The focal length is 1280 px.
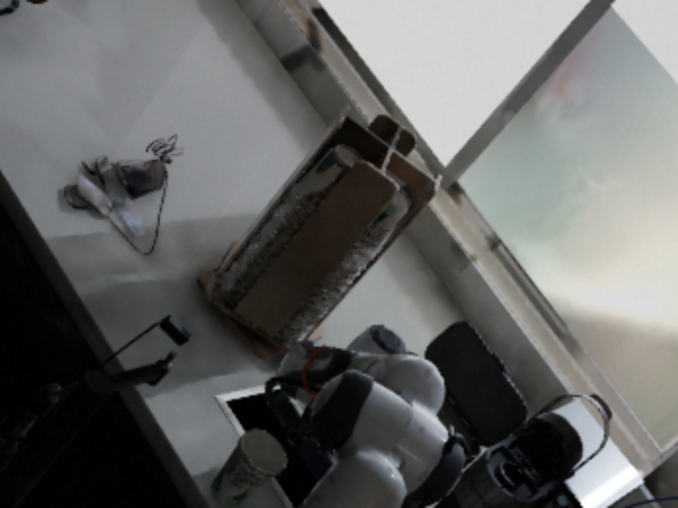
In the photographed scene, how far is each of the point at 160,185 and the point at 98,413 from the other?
527 millimetres

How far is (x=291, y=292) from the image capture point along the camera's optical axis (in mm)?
2430

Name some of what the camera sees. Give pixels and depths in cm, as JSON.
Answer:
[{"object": "wooden cup dispenser", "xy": [371, 174], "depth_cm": 226.8}]

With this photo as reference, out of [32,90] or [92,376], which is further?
[32,90]

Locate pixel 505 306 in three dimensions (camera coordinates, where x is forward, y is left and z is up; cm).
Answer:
(296.4, -38.7, -12.2)

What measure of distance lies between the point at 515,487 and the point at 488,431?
0.174 meters

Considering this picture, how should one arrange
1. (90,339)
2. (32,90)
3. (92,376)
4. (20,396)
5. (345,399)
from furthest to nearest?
1. (32,90)
2. (20,396)
3. (90,339)
4. (345,399)
5. (92,376)

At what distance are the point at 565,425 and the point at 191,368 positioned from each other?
0.687m

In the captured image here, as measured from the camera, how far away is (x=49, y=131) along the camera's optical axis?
2.600 meters

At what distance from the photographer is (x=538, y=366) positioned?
9.552ft

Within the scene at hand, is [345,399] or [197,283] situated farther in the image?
[197,283]

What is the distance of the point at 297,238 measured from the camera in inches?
93.18

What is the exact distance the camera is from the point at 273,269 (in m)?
2.412

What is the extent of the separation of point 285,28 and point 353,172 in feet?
3.820

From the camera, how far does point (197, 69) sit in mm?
3096

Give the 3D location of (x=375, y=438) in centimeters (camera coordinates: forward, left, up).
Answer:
(162.4, -4.6, -23.5)

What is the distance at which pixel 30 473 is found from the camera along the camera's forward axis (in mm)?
1457

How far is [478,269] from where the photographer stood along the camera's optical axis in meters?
3.008
